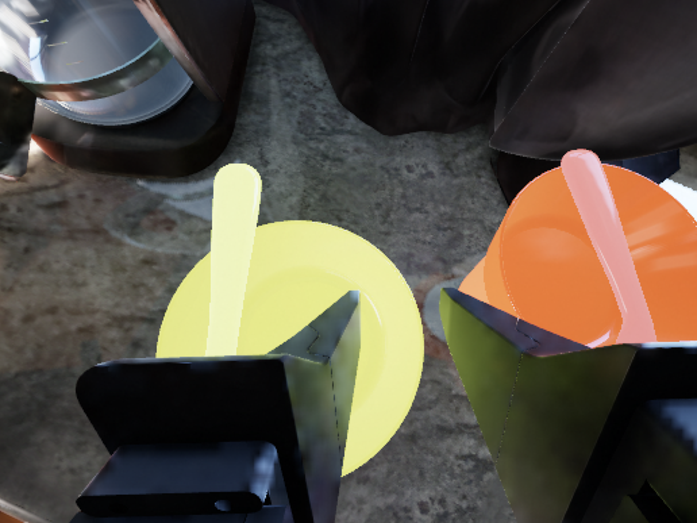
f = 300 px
[request] Is the pinkish-red plastic table knife near (613, 256) farther from the camera than the spot at pixel (557, 153), or is it the other way around?
[reply] The spot at pixel (557, 153)
[request] I want to know how far the yellow plastic table knife near (228, 202) is from the camera. Give it in m.
[reply] 0.147 metres
[request] The spot at pixel (177, 429) and the spot at pixel (346, 70): which of them is farther from the lens?
[reply] The spot at pixel (346, 70)
[request] how far away is the spot at pixel (495, 58) from the camera in this shot
Give it in m.
[reply] 0.276 metres
[request] distance from the spot at pixel (346, 70) to the pinkish-red plastic table knife near (613, 256)? Give it in m.
[reply] 0.300 metres
[request] Need to know the nearer one: the spot at pixel (87, 88) or the spot at pixel (197, 93).
[reply] The spot at pixel (87, 88)
[request] how far between the spot at pixel (678, 139) and the yellow plastic table knife near (228, 202)
Give it in m.
[reply] 0.351 metres
[request] distance from camera to the spot at pixel (678, 139)? Give it in m.
[reply] 0.232 metres
